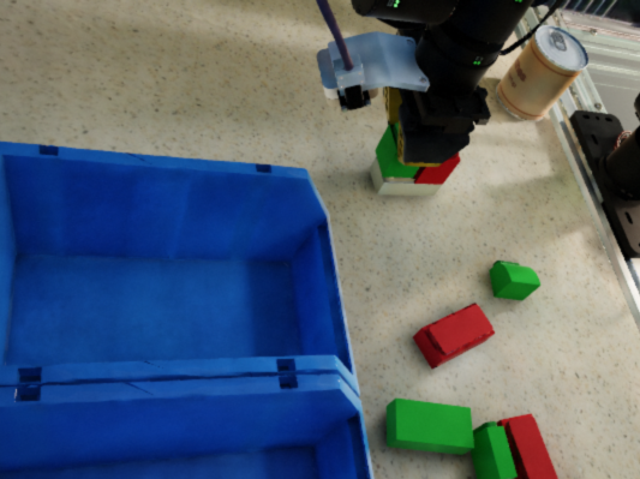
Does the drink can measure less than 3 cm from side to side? no
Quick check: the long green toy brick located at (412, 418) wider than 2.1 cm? yes
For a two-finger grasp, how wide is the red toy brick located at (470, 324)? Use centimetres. Looks like 3.3 cm.
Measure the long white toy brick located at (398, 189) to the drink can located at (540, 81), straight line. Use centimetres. Best guess: 22.9 cm.
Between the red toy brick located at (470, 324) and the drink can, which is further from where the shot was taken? The farther one is the drink can.
